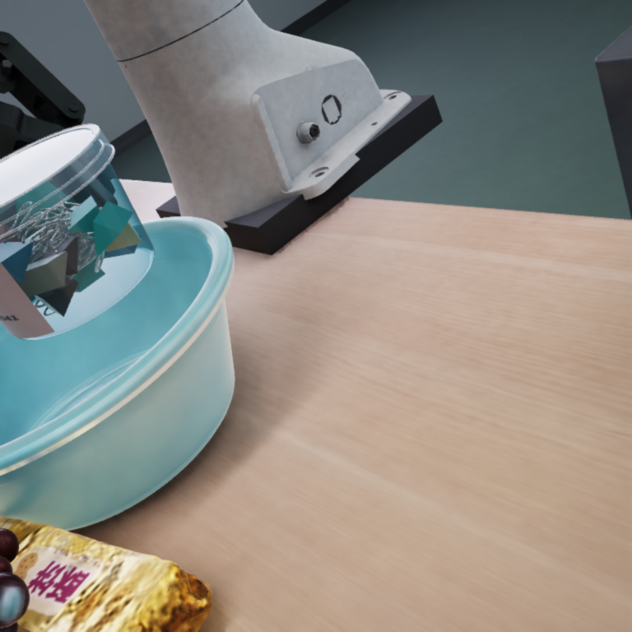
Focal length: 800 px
Question: Estimate the distance from the camera to the surface at (617, 97). (Unit: meters) A rough figure will do.
Answer: about 0.59 m

Question: is the surface at (169, 306) further away than 1 m from cam
Answer: no

Question: The surface at (169, 306) to the surface at (297, 283), how far, in meters? A rough figure will do.
Answer: about 0.09 m

Question: Distance of the surface at (350, 157) from camera < 1 m?
Answer: yes

Question: Can you measure the surface at (617, 97) to the surface at (45, 409), in meters? A rough figure will do.
Answer: about 0.46 m

Question: Compute the depth of the surface at (297, 283) in camera coordinates. (Unit: meters) A rough figure will do.
Answer: about 0.55 m

Question: How far is the surface at (285, 360) from where the picture was taken, in meters? A rough figure will do.
Answer: about 0.48 m

